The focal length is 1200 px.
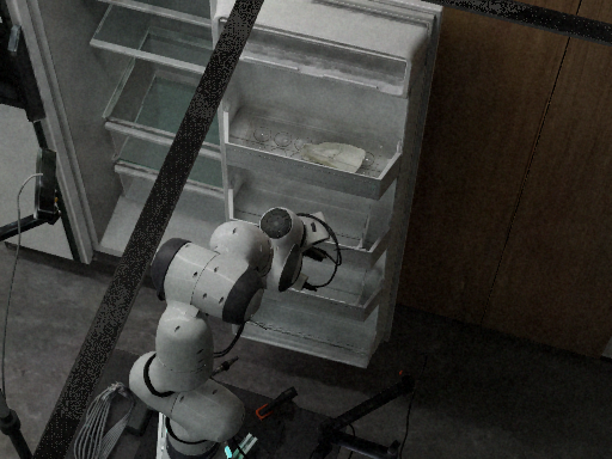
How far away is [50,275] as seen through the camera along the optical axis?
4.094 meters

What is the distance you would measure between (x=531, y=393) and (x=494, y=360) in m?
0.162

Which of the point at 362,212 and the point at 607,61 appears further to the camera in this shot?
the point at 362,212

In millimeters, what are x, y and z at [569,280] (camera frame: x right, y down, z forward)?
(781, 150, 3548)

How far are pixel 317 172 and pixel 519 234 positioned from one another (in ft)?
2.806

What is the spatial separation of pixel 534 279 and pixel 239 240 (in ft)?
5.179

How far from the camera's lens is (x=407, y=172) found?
2962 millimetres

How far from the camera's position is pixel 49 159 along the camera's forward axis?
8.467ft

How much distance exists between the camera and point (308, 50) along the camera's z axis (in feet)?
8.669

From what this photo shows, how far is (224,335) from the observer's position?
3987 mm

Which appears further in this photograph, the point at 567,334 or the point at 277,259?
the point at 567,334

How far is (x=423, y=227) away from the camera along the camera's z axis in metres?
3.547

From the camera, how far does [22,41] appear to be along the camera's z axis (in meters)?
2.979

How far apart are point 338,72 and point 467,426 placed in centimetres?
161.9

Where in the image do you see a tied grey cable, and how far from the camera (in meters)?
[105, 442], 2.778 meters

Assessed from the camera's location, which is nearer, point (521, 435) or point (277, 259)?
point (277, 259)

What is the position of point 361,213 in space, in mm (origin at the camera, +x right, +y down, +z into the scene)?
(149, -43, 3205)

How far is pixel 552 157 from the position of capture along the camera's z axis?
3.073 metres
